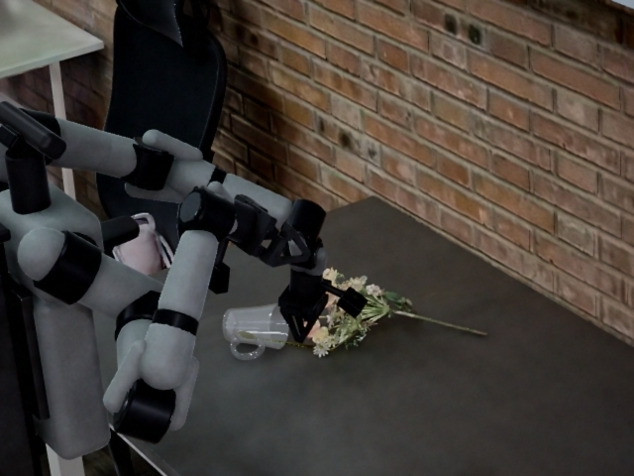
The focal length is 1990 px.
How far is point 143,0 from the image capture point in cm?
430.5

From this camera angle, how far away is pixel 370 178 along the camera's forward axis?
158.59 inches

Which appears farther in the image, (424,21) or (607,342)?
(424,21)

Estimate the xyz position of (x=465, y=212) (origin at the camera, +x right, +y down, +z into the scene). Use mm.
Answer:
(281, -48, 3764)

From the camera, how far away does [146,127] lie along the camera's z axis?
441.2 centimetres

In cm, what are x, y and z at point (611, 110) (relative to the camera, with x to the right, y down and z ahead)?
(48.7, -21.1, 328.5)

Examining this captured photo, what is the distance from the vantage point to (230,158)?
14.948ft

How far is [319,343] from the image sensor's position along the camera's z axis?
3.48 metres

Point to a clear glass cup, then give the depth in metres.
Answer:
(245, 327), 3.491 metres

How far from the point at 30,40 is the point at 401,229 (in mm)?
1488

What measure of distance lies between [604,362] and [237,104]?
1.35 m

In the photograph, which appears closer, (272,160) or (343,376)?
(343,376)

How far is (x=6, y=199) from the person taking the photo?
3.06 m

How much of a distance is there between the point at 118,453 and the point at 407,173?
1.01m

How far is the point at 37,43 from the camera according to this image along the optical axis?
496.5 centimetres

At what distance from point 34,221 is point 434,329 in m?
0.86

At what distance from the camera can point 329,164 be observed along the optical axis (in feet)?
13.65

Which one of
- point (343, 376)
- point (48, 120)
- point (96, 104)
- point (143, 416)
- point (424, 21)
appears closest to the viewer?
point (143, 416)
